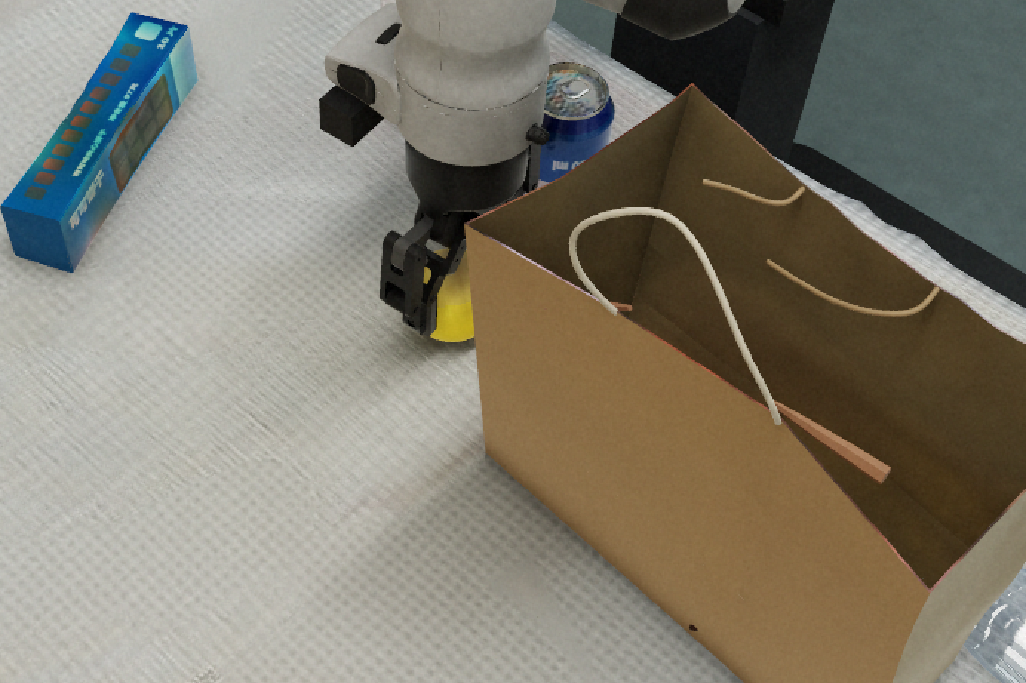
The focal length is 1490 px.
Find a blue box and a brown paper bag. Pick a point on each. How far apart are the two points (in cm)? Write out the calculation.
Blue box: at (111, 126), depth ≈ 106.9 cm
Brown paper bag: at (688, 344), depth ≈ 91.2 cm
Offset across the image ≈ 41.6 cm
Depth offset = 106.9 - 91.2 = 15.7 cm
Straight-line distance = √(offset across the image² + depth offset²) = √(41.6² + 15.7²) = 44.5 cm
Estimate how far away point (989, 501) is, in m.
0.768
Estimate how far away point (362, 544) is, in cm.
92.0
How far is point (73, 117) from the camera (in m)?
1.073
